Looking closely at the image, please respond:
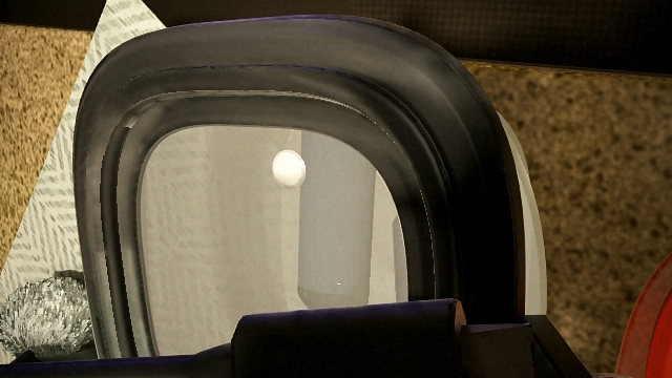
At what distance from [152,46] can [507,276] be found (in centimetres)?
12.8

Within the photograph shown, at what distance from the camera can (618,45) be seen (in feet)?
3.282

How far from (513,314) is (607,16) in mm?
984

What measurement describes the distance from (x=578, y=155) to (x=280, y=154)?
0.382 feet

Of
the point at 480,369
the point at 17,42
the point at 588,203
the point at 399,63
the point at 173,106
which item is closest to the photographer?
the point at 480,369

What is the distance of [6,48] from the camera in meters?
0.422

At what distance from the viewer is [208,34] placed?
185mm

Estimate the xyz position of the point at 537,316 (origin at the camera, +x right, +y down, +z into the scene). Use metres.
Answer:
(0.051, 0.032, 0.158)

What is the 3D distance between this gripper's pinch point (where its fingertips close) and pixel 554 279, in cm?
9.6

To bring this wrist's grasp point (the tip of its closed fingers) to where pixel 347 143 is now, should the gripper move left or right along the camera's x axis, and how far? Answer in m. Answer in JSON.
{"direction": "left", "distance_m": 0.034}

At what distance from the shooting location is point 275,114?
185mm

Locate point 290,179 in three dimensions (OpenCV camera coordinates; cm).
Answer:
(-1.4, -0.3, 18.7)

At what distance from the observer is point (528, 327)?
2.53 inches

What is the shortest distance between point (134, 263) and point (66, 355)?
19.2cm

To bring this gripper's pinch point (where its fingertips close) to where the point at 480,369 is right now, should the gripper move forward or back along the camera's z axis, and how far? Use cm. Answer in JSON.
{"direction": "back", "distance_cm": 10.0}

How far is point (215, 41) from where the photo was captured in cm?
18.3

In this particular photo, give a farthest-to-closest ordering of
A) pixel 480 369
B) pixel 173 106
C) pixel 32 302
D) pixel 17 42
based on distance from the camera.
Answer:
pixel 17 42
pixel 32 302
pixel 173 106
pixel 480 369

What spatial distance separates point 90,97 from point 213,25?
0.059 m

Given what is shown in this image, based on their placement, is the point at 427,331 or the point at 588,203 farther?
the point at 588,203

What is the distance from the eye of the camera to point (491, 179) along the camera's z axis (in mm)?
148

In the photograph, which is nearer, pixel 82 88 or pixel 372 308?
pixel 372 308

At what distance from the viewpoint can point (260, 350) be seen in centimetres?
7.1

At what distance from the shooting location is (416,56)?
152 mm

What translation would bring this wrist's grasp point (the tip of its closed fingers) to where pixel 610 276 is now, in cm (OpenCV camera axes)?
(6.6, -0.9, 7.0)

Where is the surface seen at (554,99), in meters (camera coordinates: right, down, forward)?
(0.082, -0.034, 0.234)
